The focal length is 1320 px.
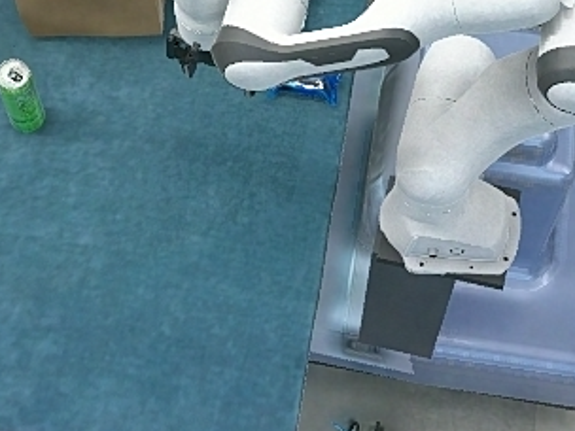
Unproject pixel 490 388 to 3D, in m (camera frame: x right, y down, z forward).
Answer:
(0.399, 0.340, 2.612)

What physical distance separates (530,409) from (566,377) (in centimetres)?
28.4

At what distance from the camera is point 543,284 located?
255.5 centimetres

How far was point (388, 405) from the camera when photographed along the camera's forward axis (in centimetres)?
277.4

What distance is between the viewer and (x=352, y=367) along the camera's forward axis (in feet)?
8.720

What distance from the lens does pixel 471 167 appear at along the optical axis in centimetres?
173.9

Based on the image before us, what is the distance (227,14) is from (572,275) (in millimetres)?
1203

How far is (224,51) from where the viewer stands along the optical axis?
1577 millimetres

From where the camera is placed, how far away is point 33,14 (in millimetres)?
2192

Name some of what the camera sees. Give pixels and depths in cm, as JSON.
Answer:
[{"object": "green drink can", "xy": [27, 95], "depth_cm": 209.4}]

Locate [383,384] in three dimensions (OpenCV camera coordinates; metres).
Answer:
(0.201, 0.355, 2.792)

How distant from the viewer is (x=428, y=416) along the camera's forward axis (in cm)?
276.4

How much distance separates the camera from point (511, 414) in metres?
2.766
